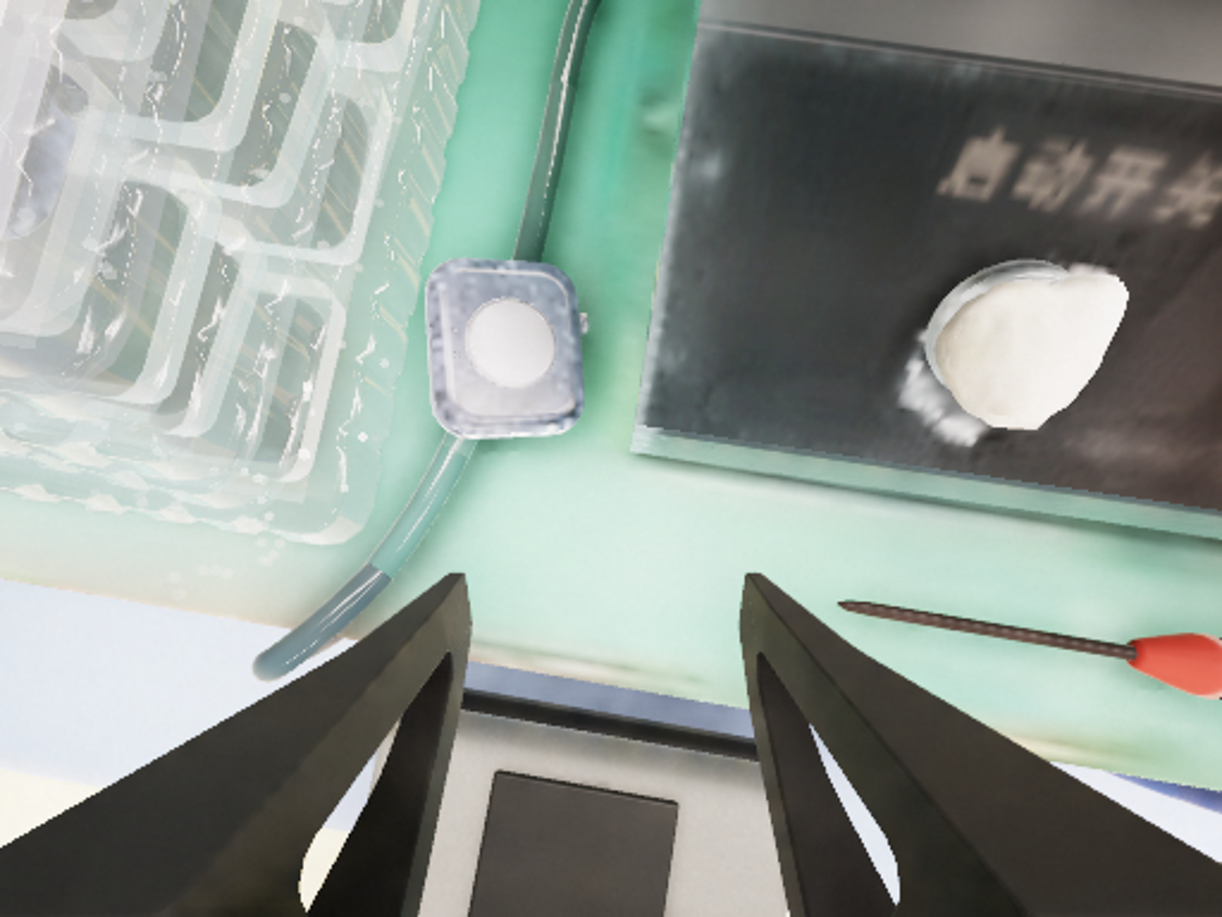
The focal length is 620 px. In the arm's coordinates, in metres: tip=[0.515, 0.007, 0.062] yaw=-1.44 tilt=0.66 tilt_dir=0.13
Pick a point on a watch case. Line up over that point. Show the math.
Watch case: at (526, 345)
Where the gripper would land: (606, 585)
Gap right in the image ≈ -0.020 m
Gap up in the image ≈ 0.059 m
Image right, in the arm's axes = (cos(yaw), sin(yaw)) = (cos(-1.44), sin(-1.44)) = (0.130, -0.991)
Image up, in the arm's axes = (-sin(yaw), cos(yaw)) = (0.991, 0.130)
Move = gap right × image right + gap up × image up = -0.020 × (0.130, -0.991) + 0.059 × (0.991, 0.130) = (0.056, 0.027) m
Target = tip + move = (0.515, 0.007) + (0.056, 0.027) = (0.571, 0.034) m
Distance to move = √(0.056² + 0.027²) = 0.062 m
Lined up to begin with (within 0.02 m)? 0.062 ≥ 0.02, so no
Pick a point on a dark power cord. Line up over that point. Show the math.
Dark power cord: at (406, 524)
Where the gripper would land: (606, 585)
Gap right in the image ≈ -0.049 m
Gap up in the image ≈ 0.016 m
Image right, in the arm's axes = (cos(yaw), sin(yaw)) = (cos(-1.44), sin(-1.44)) = (0.130, -0.991)
Image up, in the arm's axes = (-sin(yaw), cos(yaw)) = (0.991, 0.130)
Move = gap right × image right + gap up × image up = -0.049 × (0.130, -0.991) + 0.016 × (0.991, 0.130) = (0.009, 0.051) m
Target = tip + move = (0.515, 0.007) + (0.009, 0.051) = (0.524, 0.058) m
Distance to move = √(0.009² + 0.051²) = 0.052 m
Lined up to begin with (within 0.02 m)? 0.052 ≥ 0.02, so no
